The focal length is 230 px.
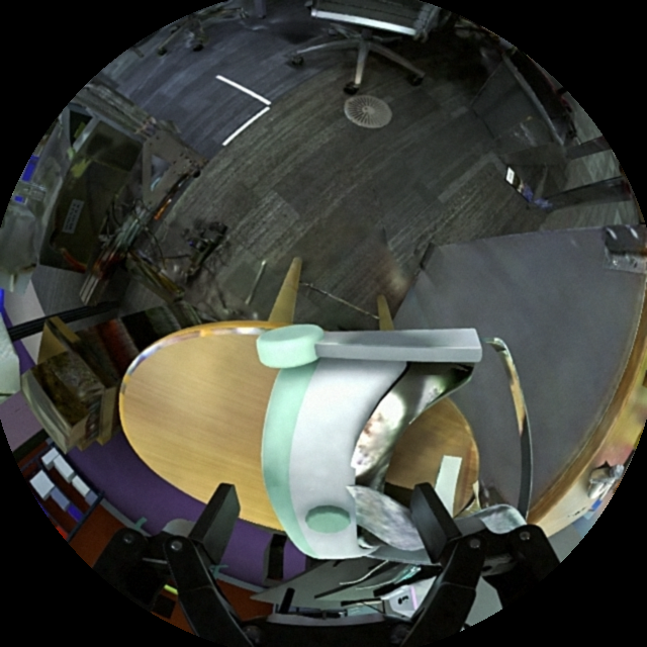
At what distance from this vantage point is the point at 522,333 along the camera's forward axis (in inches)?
10.21

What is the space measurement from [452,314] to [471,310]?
0.07m

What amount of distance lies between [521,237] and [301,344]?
0.48 meters

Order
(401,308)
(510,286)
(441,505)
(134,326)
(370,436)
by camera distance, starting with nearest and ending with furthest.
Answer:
(441,505), (370,436), (510,286), (134,326), (401,308)

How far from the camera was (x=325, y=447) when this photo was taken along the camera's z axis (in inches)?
3.95

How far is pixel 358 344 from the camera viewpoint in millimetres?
99

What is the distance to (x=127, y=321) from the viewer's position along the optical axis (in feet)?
1.70

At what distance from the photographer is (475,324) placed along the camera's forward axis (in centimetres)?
38.0

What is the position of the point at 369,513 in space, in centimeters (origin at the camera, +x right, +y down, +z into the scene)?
(2.5, 10.5, 9.7)

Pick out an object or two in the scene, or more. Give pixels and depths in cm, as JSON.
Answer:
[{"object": "box", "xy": [64, 343], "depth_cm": 28.5}, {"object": "white vr headset", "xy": [383, 385], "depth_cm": 10.3}, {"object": "carton", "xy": [77, 410], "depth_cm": 21.4}]

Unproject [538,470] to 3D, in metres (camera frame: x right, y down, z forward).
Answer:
(0.239, 0.163, 0.140)

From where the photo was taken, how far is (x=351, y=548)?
0.342 ft

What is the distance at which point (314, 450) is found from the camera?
101mm

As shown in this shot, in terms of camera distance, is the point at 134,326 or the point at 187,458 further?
the point at 134,326

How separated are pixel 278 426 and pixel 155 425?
0.17 metres

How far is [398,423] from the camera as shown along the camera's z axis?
0.315ft

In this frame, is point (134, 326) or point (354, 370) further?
point (134, 326)

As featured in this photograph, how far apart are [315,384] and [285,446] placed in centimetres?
3.5
